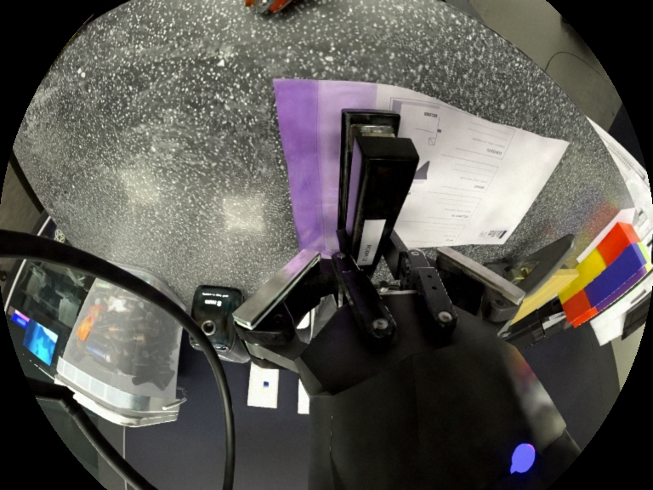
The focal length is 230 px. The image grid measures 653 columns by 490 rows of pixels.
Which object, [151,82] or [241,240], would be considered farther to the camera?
[241,240]

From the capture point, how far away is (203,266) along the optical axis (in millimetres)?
284

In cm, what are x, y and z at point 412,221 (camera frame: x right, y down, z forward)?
(8.8, -2.4, 21.9)

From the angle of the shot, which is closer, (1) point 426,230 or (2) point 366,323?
(2) point 366,323

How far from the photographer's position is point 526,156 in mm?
144

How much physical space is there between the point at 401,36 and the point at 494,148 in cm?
12.2

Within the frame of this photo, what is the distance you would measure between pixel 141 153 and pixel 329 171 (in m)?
0.17

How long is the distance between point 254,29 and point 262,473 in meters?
0.68

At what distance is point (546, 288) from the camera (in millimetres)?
288

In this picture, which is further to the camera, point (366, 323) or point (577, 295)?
point (577, 295)

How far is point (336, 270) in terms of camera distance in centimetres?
11.3

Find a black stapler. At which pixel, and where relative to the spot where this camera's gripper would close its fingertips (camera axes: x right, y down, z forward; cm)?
(376, 196), offset (-0.4, -2.1, -6.2)

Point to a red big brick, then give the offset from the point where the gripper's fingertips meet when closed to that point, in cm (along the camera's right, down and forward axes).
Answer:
[571,305], offset (65.4, 17.2, 17.3)

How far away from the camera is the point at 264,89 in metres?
0.12

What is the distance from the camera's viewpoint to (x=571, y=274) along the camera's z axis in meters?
0.26

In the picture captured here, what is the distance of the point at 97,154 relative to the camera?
12.9 cm

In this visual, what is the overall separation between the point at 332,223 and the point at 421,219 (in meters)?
0.09

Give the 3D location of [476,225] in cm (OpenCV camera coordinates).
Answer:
(17.5, -2.2, 22.4)

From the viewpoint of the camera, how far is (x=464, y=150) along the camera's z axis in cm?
15.1
